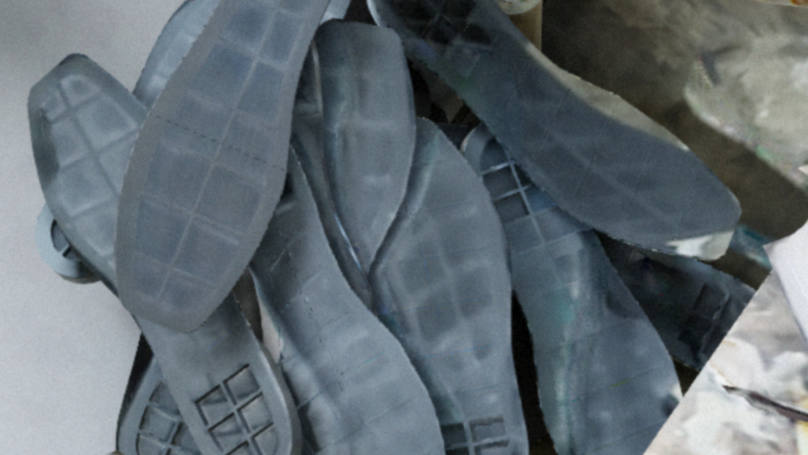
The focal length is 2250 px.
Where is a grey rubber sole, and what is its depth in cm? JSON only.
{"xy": [226, 144], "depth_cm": 131.8}
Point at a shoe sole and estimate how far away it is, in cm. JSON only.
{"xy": [247, 390], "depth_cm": 135.9}
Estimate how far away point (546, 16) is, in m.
1.616
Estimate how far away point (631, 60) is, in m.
1.608
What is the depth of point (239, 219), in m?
1.323
